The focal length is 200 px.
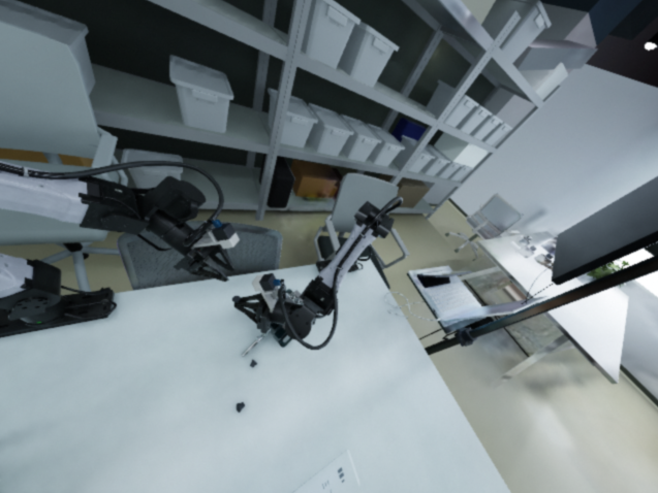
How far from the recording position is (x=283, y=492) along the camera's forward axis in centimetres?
43.0

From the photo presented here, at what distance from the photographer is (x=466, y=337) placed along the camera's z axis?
0.80 m

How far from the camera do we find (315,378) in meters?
0.59

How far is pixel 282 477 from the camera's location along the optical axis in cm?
44.3

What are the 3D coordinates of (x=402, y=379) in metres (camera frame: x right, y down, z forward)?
(0.254, 0.466, 0.693)

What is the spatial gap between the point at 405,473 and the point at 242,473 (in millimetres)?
422

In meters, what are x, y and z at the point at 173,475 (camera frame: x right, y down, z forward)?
(-0.306, 0.452, 0.389)

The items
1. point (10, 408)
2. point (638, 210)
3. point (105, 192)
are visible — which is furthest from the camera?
point (638, 210)

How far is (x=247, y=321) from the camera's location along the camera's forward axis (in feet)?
2.02

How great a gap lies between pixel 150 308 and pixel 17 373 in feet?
0.70

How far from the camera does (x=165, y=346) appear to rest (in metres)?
0.51

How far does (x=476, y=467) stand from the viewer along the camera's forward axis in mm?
607

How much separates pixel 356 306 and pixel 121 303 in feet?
2.38

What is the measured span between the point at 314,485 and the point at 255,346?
13.29 inches

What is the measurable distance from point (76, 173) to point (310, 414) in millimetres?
693

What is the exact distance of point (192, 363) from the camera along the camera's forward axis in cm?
50.5

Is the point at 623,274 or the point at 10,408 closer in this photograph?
the point at 10,408

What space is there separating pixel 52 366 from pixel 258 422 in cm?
44.9

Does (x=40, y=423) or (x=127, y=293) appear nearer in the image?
(x=40, y=423)

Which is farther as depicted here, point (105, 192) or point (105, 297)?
point (105, 297)

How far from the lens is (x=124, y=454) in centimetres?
38.3

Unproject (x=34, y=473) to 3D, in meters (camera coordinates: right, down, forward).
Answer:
(-0.500, 0.388, 0.337)

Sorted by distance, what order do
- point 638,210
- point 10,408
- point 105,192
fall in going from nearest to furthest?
point 105,192 < point 10,408 < point 638,210
